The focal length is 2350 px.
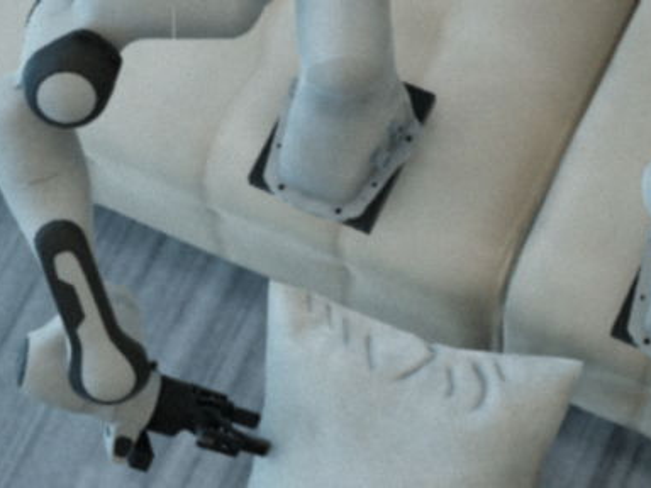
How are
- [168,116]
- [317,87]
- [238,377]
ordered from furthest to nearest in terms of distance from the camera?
[238,377] → [168,116] → [317,87]

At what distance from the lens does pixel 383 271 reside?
10.130ft

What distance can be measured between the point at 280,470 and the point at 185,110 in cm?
48.7

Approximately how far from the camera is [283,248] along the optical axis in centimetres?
320.0

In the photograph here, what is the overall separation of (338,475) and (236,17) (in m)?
0.660

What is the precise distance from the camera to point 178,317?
3405 mm

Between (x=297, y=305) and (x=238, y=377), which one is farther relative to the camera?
(x=238, y=377)

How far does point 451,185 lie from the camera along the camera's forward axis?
303.4cm

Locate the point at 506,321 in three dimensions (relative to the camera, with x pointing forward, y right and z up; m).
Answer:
(3.063, 0.235, -0.101)

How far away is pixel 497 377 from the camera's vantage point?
296.7 cm

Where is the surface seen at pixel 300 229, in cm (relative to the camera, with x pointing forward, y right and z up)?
(309.5, -3.2, 1.9)

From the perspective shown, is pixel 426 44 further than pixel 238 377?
No

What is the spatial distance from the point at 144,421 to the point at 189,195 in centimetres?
33.6

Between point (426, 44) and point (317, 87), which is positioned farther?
point (426, 44)

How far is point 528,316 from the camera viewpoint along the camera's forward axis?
119.20 inches

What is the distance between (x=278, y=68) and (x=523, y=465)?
0.610 metres

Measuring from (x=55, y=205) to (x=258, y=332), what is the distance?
0.666 meters

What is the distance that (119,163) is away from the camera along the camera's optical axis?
3.176 metres

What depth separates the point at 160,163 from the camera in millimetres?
3132

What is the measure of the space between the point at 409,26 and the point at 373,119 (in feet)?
0.841

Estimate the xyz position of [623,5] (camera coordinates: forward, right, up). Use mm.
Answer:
(3116, 395, 316)

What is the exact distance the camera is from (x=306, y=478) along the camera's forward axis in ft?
9.934

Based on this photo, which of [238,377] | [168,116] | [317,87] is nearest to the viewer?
[317,87]
